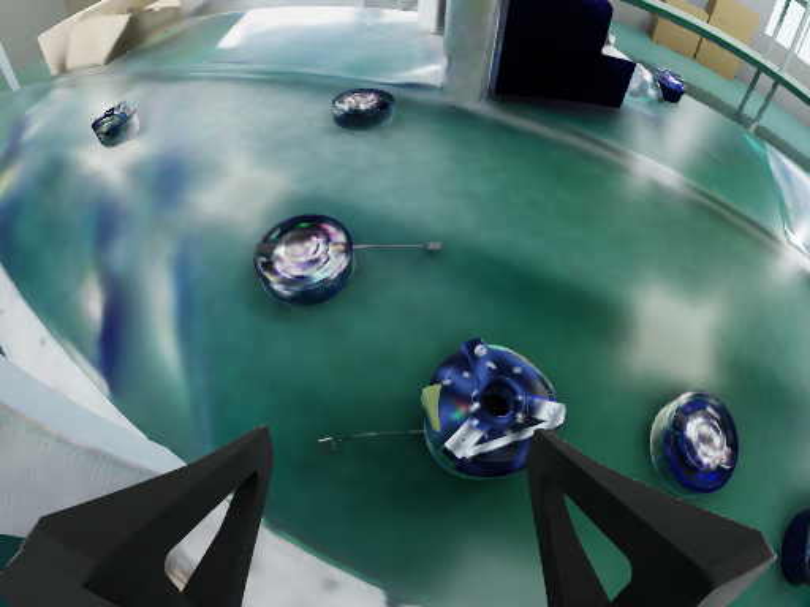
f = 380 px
the blue cylinder @ column 497, row 426 along-axis offset from the gripper tips (centimeters): 3.4
remaining stroke from the jaw tips to pixel column 200, row 157 (centimeters): 26.8
the short dark cylinder @ column 348, row 116 approach depth from the fingertips (centimeters): 28.3
distance from fingertips to pixel column 658, row 266 (centimeters): 26.4
end effector to pixel column 548, row 255 axial (centimeters): 16.7
the blue cylinder @ column 497, row 426 horizontal side vs hand: right
Gripper-view vertical move to the short dark cylinder @ column 348, row 116: up
